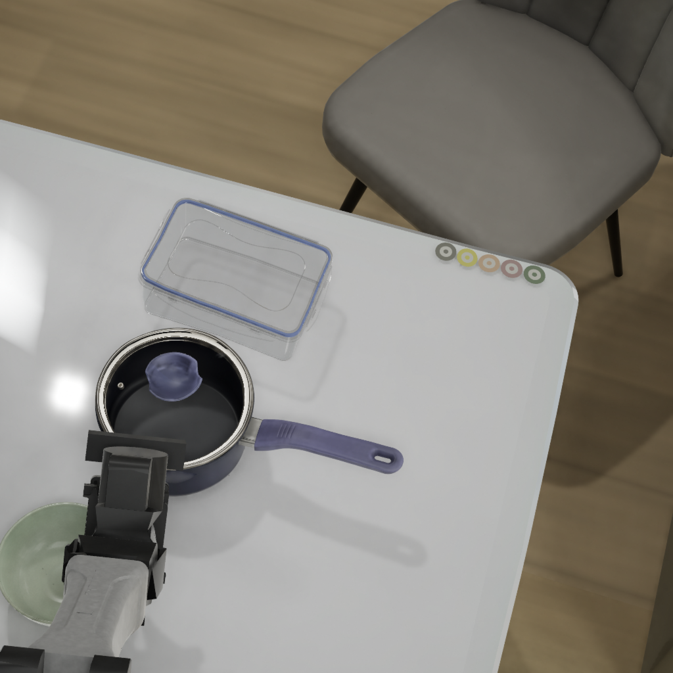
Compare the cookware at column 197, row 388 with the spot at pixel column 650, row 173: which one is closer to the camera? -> Measured from the camera, the closer of the cookware at column 197, row 388 and the spot at pixel column 650, row 173 is the cookware at column 197, row 388.
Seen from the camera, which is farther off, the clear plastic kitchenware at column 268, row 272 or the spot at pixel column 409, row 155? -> Comparing how far the clear plastic kitchenware at column 268, row 272 and the spot at pixel column 409, row 155 are from the camera, the farther is the spot at pixel column 409, row 155.
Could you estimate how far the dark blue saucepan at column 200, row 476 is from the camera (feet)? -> The depth of the dark blue saucepan at column 200, row 476 is 5.2 ft.
